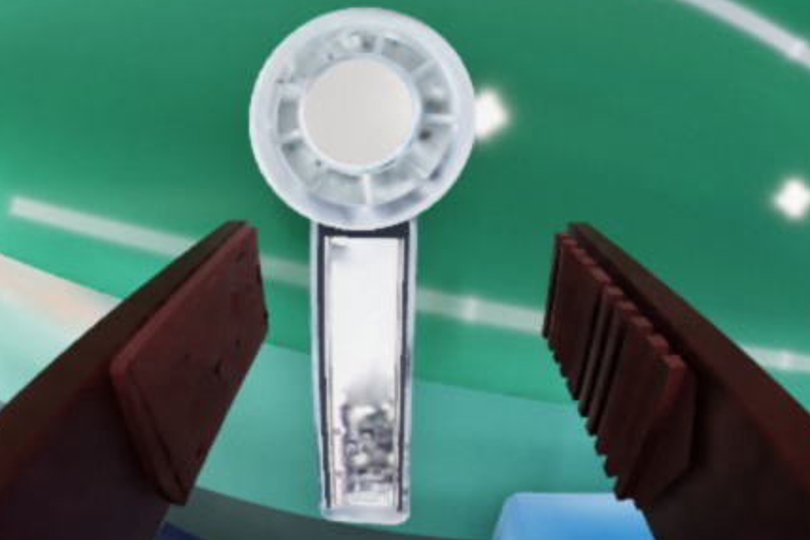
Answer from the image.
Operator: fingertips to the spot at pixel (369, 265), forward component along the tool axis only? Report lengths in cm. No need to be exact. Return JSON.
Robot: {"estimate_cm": 5}
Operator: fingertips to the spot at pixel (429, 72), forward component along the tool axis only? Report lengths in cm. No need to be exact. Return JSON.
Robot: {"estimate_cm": 4}
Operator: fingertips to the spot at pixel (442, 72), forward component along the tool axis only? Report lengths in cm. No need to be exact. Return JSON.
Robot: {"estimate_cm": 4}
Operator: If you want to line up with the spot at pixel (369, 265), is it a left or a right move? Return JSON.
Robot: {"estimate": "left"}
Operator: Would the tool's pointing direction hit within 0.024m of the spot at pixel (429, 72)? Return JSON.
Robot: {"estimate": false}
